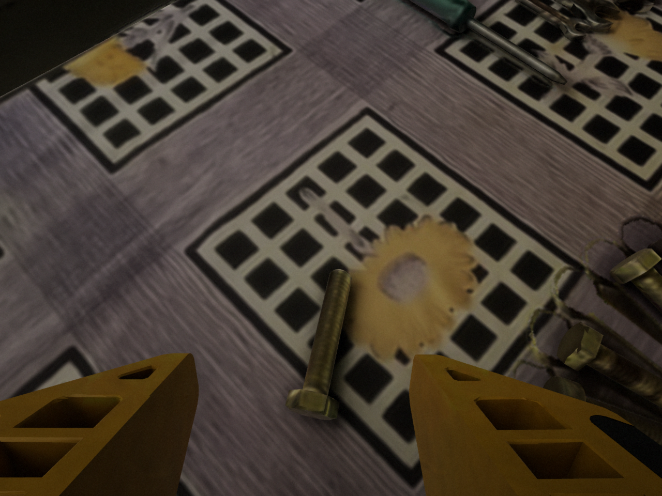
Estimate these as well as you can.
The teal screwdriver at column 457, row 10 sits 23.4 cm from the camera.
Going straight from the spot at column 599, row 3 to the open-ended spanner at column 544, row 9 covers 3.2 cm.
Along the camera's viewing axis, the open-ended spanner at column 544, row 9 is 25.0 cm out.
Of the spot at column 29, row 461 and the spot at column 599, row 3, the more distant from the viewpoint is the spot at column 599, row 3.
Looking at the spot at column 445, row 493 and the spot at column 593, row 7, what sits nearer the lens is the spot at column 445, row 493.
